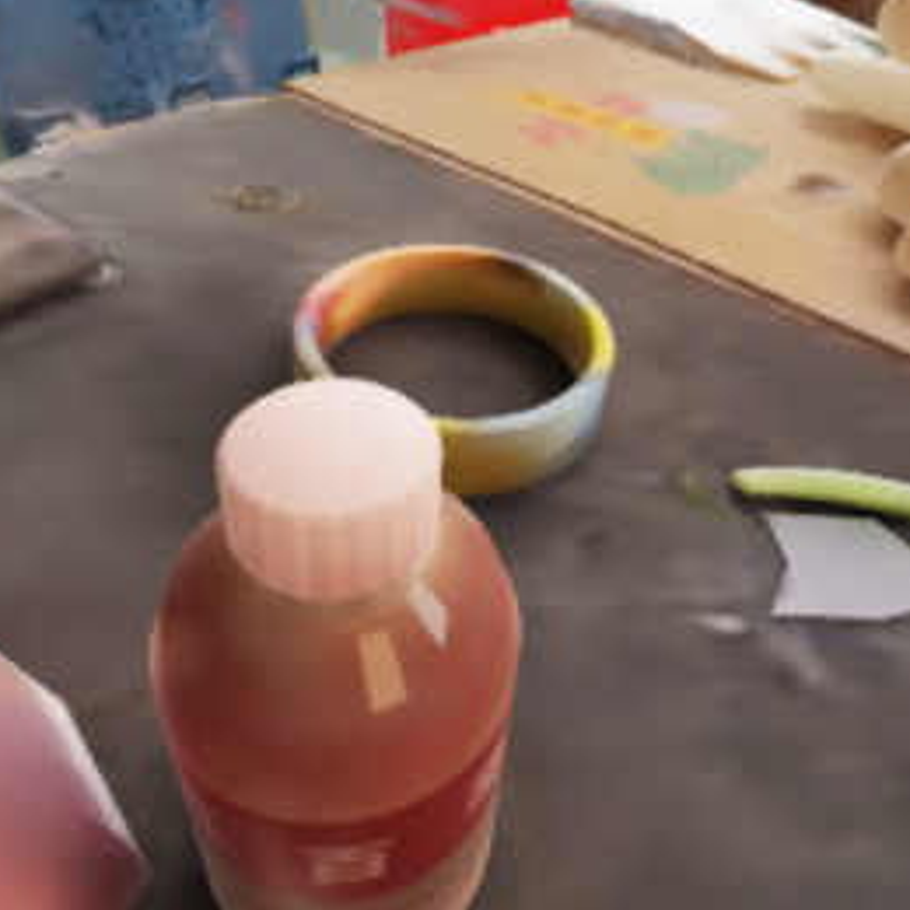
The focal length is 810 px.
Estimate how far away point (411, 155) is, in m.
0.60
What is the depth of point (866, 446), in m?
0.38
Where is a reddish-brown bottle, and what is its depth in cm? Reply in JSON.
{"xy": [334, 719], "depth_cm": 14.1}
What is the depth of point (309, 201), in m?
0.53
